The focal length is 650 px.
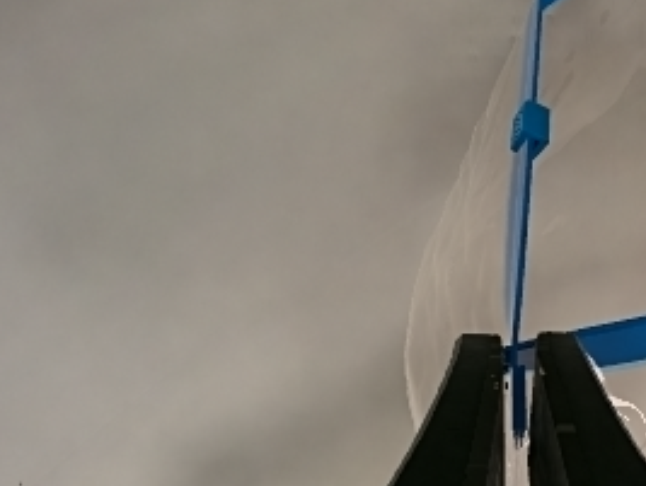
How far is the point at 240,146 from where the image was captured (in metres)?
0.168

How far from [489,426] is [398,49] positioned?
137mm

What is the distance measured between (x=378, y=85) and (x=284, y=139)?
32 mm

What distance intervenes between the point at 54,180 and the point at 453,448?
11.9cm

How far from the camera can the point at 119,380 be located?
0.552 ft

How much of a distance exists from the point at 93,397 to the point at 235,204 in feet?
0.210

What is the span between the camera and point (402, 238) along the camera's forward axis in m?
0.202

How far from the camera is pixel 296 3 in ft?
0.537

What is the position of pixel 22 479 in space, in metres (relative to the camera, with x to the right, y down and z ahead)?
(-0.086, 0.061, 0.159)

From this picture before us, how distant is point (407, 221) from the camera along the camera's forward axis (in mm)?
202

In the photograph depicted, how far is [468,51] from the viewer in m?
0.194

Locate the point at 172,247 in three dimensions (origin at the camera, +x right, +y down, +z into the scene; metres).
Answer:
(-0.039, 0.001, 0.167)

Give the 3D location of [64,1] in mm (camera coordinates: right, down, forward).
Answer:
(-62, -55, 136)

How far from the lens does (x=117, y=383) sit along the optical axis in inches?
6.61

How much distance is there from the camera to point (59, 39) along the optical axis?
13.9cm

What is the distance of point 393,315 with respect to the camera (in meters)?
0.209

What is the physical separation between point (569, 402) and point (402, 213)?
13.3 cm
